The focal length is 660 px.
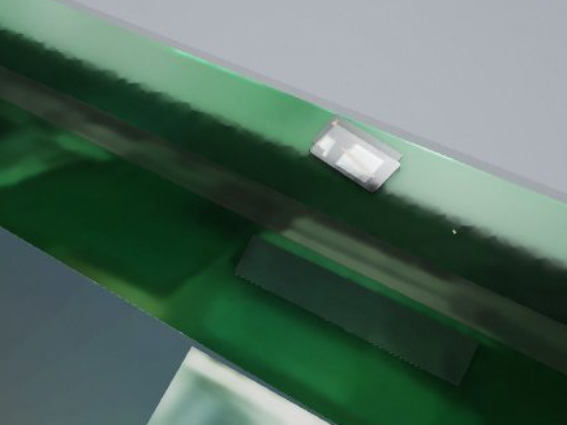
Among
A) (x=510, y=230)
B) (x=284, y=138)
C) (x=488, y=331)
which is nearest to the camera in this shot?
(x=488, y=331)

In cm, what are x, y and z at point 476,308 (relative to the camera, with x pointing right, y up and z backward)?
(40.1, -19.9, -137.3)

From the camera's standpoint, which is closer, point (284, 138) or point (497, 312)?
point (497, 312)

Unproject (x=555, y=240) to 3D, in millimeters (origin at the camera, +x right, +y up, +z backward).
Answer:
(582, -60, -1413)

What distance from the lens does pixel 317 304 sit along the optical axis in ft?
4.735

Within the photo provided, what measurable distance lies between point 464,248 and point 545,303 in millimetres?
198

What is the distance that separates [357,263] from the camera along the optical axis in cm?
145.9

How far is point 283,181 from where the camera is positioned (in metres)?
1.594

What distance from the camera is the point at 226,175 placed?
1611 millimetres

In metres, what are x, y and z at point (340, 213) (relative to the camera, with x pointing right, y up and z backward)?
(0.133, -0.001, -1.533)

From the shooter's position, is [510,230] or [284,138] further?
[284,138]

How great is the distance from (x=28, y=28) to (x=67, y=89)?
28.2 centimetres

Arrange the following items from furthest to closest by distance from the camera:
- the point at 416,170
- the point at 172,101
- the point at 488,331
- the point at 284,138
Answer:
the point at 172,101 → the point at 284,138 → the point at 416,170 → the point at 488,331

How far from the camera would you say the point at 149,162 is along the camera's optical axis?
5.474 ft

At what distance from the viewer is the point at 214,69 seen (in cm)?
176.5

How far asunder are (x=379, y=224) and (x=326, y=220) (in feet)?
0.399

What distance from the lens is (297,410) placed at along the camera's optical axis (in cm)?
137.0

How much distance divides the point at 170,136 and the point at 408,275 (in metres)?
0.711

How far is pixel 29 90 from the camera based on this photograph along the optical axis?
1837 millimetres

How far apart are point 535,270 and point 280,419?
61.8 centimetres

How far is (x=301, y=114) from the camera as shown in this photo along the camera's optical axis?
165.9 cm

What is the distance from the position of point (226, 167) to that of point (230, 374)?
1.669ft

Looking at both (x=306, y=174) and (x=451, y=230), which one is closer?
(x=451, y=230)
